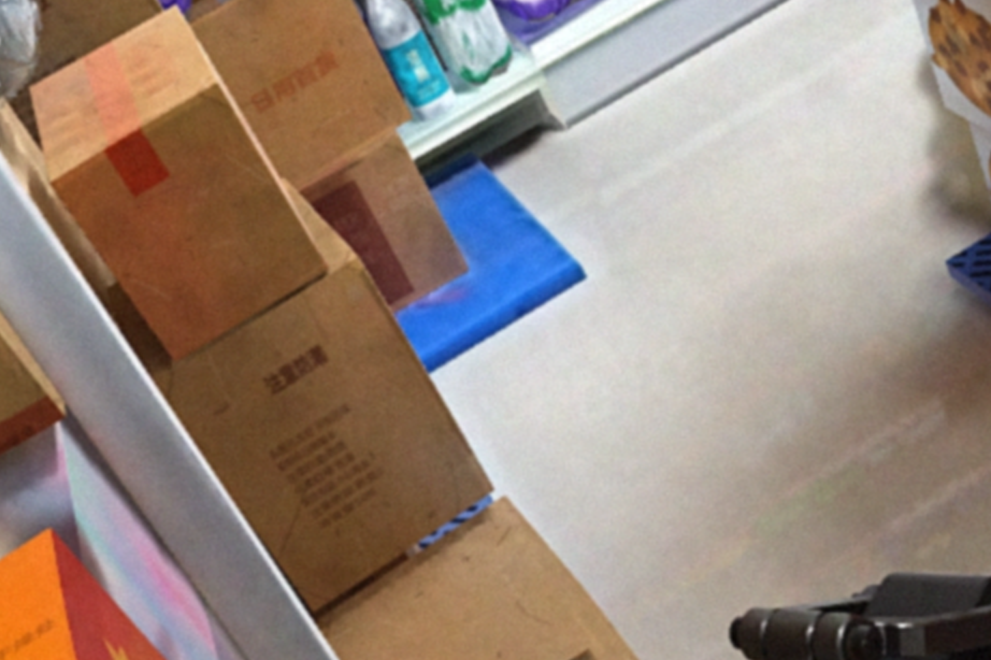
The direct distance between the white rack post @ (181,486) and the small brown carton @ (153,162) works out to 0.702 metres.
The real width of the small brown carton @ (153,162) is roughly 0.187 metres.
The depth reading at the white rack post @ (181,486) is 0.848 metres.
